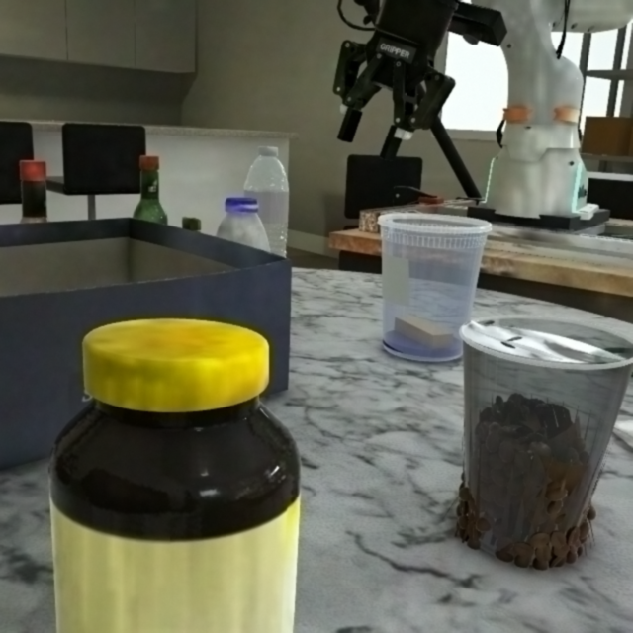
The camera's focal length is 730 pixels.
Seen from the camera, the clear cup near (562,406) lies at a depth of 364 millimetres.
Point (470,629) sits 347 millimetres from the camera.
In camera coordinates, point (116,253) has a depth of 795 millimetres.
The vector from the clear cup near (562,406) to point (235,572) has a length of 208 millimetres.
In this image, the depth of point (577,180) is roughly 1136 millimetres.
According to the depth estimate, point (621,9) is 1080 millimetres from the camera.
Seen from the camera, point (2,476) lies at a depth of 472 millimetres.
